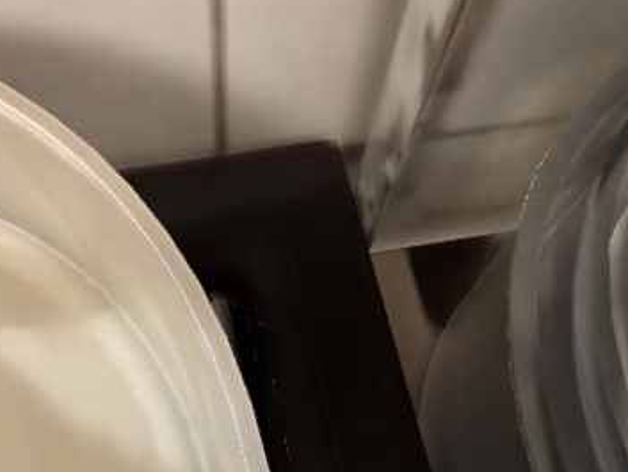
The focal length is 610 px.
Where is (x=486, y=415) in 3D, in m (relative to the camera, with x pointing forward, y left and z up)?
(0.220, -0.061, -0.066)

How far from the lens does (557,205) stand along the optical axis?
0.318 metres

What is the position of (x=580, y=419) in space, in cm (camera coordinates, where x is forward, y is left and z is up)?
(19.3, -8.2, -5.8)

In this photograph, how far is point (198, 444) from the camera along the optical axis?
0.561 feet

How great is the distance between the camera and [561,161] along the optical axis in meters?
0.229

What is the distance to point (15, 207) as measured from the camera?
7.58 inches

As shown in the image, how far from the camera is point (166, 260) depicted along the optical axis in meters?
0.136

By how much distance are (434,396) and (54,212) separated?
0.634 ft

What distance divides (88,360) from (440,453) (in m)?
0.162

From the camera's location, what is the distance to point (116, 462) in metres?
0.168

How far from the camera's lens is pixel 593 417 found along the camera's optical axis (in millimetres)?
187

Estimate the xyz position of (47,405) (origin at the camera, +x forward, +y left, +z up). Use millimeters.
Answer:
(174, 83, -52)

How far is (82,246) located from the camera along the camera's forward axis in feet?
0.603

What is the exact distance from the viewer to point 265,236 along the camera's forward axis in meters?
0.300
